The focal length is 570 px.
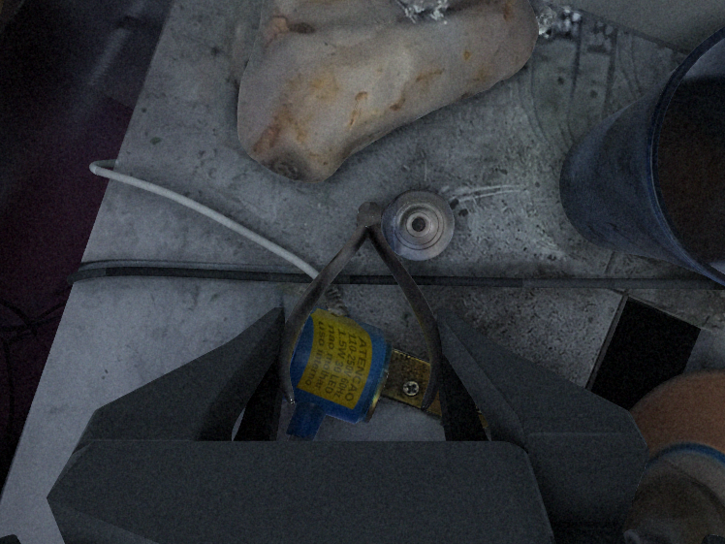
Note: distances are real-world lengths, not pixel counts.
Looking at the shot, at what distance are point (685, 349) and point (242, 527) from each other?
316 mm

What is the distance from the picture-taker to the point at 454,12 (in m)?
0.215

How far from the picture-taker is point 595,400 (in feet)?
0.322

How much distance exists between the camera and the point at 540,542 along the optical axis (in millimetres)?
73

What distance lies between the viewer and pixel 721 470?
7.76 inches

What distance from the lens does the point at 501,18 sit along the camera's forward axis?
22.0 cm

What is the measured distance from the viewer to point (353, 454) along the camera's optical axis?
0.086m

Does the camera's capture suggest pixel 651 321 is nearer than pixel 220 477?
No

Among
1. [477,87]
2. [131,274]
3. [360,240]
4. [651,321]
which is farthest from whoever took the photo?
[651,321]

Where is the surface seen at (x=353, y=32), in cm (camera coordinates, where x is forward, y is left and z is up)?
(20.8, 0.3, 8.7)

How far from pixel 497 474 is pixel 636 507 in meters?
0.178

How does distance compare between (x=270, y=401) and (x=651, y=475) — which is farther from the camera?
(x=651, y=475)

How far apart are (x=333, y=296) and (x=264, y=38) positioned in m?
0.102

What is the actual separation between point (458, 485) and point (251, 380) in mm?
57

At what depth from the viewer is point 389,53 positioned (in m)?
0.207

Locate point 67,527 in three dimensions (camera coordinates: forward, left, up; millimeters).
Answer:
(83, 43, -37)

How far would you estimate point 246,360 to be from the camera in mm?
118
